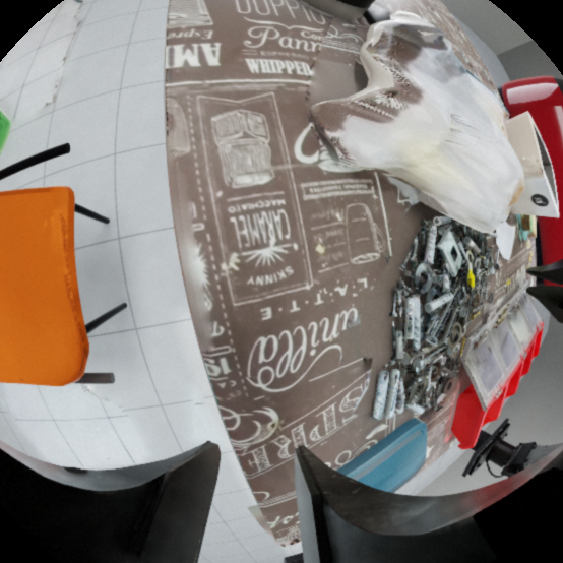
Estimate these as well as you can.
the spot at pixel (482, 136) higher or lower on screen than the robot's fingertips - higher
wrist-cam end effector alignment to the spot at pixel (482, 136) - 16.6 cm right, 17.0 cm up
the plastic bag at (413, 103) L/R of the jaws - right
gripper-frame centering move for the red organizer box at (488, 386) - 28.4 cm right, 9.2 cm down
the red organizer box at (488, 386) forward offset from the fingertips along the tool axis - 9.4 cm
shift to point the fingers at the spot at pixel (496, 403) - 34.3 cm right, 14.4 cm down
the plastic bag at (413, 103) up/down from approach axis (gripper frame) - 17.7 cm up
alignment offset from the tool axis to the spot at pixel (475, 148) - 15.9 cm right, 15.8 cm up
